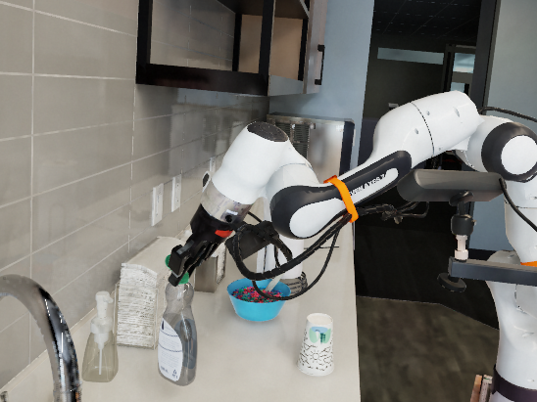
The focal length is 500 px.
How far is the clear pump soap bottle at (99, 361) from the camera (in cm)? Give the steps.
Real size ≈ 10.1 cm
Endpoints: (99, 333), (99, 382)
Size in the image = 382 − 333 = 49 px
Depth = focal length × real size / size in the image = 500 × 10.1 / 49 = 103.1 cm
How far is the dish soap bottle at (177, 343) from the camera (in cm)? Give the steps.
Real size ≈ 19.6 cm
Endpoints: (177, 285), (177, 385)
Size in the image = 385 − 285 = 100 px
Depth = focal length × real size / size in the image = 500 × 19.6 / 100 = 98.0 cm
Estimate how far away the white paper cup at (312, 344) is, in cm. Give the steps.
Real size ≈ 7.0 cm
Endpoints: (301, 344), (332, 344)
Size in the image = 332 − 301 = 31 px
Depth = focal length × real size / size in the image = 500 × 7.0 / 31 = 112.9 cm
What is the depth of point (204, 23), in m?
1.737
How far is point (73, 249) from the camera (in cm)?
100.0
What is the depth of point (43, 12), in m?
0.826
